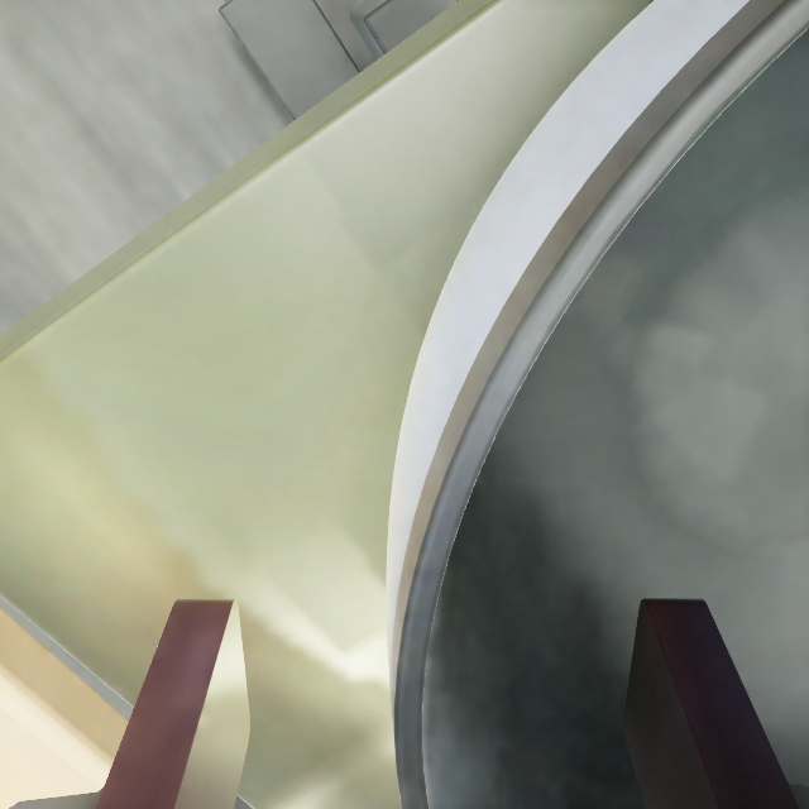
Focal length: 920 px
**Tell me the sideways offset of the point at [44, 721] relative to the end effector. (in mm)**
82mm to the left

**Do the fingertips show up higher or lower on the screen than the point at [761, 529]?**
lower

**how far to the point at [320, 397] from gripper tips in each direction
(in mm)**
18mm to the left, 11mm up, 51mm forward

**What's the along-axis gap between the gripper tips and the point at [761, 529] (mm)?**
63mm

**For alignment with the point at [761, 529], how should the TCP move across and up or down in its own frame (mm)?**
66mm to the right, 23mm down

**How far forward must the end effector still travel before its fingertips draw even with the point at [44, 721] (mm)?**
61mm

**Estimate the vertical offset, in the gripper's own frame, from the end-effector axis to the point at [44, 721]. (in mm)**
71mm down

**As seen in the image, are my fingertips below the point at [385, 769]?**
no

